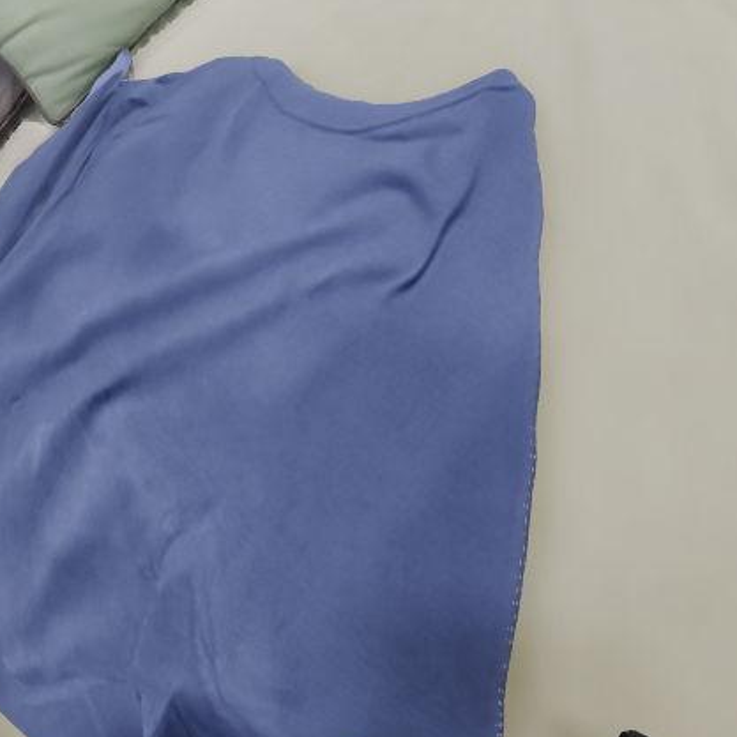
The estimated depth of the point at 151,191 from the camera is 10.2 inches.
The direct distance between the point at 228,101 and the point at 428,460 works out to 8.8 inches.
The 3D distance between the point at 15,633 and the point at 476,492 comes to 8.5 inches.
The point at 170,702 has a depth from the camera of 6.2 inches.
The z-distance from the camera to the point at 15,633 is 7.7 inches.
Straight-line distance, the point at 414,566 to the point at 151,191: 8.8 inches.
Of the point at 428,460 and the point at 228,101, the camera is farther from the point at 228,101.
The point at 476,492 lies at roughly 5.7 inches from the camera.
